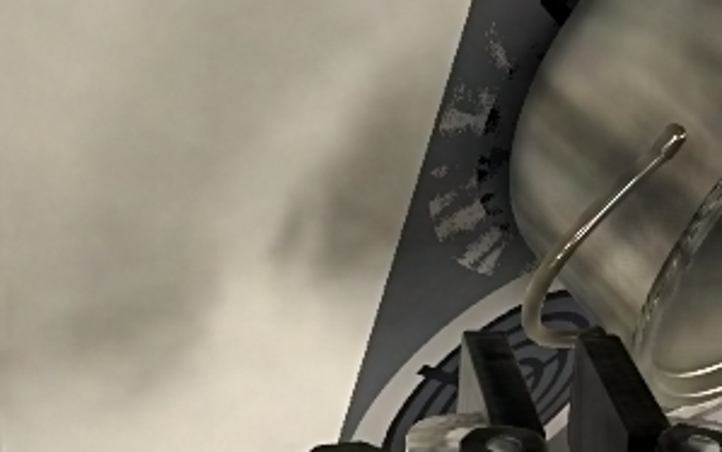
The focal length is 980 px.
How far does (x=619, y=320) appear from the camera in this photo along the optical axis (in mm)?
198

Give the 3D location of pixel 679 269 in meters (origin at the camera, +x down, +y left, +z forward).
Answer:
(0.008, -0.057, 0.173)

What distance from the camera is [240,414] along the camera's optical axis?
0.775 feet

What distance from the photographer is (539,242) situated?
21.8 cm

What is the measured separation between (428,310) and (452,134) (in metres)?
0.06

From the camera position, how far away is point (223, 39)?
0.532 feet

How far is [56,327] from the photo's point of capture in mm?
184

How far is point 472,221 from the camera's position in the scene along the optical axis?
235mm

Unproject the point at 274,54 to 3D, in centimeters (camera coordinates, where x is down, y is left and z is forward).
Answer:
(-2.9, 1.5, 17.0)

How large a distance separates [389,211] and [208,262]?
43 mm

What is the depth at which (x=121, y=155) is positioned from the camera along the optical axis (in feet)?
0.55

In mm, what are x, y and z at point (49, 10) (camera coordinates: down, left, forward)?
(-30, 44, 143)

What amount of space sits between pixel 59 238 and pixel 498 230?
0.11 m

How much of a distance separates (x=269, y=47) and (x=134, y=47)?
0.02 m

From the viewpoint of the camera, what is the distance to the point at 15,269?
17.0cm

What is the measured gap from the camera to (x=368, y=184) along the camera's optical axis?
0.21 meters

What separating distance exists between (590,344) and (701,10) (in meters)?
0.06
